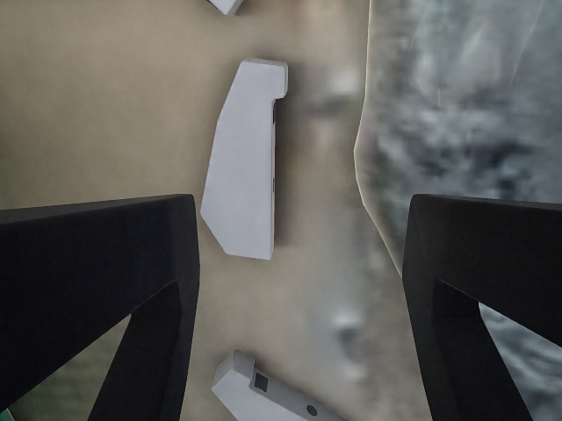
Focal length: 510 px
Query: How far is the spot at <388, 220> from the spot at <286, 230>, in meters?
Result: 0.031 meters
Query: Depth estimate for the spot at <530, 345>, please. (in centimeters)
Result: 9.1 centimeters
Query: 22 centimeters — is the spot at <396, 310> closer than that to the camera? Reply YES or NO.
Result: YES
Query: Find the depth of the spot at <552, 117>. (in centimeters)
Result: 6.9 centimeters
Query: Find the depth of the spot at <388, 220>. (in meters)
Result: 0.093 meters
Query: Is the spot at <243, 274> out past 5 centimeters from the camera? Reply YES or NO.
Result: YES
